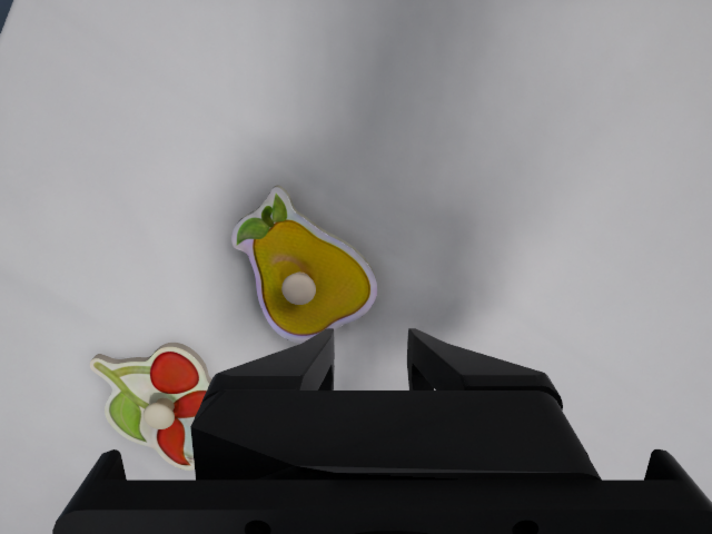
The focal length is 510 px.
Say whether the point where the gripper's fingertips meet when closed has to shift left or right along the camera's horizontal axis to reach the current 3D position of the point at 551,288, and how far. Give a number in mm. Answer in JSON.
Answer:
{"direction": "right", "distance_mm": 75}

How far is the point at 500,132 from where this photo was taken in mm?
186

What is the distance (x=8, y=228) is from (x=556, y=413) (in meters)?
0.207

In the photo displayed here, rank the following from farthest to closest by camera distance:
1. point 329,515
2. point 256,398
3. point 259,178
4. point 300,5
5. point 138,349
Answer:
point 138,349, point 259,178, point 300,5, point 256,398, point 329,515

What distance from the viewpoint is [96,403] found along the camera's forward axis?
0.230 m

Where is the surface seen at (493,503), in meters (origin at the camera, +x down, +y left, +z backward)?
(0.035, -0.020, -0.076)

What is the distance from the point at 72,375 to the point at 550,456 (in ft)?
0.692

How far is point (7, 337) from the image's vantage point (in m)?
0.217

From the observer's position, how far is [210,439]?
9.1 cm

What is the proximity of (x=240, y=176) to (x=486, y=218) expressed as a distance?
0.095 meters

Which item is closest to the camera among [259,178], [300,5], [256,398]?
[256,398]

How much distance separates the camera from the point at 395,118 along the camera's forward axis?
184 mm

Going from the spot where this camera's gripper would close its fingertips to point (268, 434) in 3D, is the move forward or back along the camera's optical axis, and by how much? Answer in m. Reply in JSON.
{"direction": "back", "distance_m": 0.089}

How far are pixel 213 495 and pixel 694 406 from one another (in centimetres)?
23.4

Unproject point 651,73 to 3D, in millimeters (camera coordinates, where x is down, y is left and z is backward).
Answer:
(-67, -103, -178)

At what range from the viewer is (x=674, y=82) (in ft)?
0.588

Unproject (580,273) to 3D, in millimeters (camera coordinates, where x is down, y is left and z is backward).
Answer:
(2, -91, -206)

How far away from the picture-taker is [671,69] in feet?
0.583

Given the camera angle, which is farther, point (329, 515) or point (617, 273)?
point (617, 273)

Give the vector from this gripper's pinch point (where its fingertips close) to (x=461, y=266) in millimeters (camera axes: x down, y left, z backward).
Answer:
(-28, -37, -24)

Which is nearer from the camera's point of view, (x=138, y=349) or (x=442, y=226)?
(x=442, y=226)

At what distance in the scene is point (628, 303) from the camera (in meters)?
0.211

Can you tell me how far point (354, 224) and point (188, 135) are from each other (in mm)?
69

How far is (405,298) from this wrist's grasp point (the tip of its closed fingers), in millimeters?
36

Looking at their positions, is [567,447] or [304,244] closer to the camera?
[567,447]

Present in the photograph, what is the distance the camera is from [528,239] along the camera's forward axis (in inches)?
7.90

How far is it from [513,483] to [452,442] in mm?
13
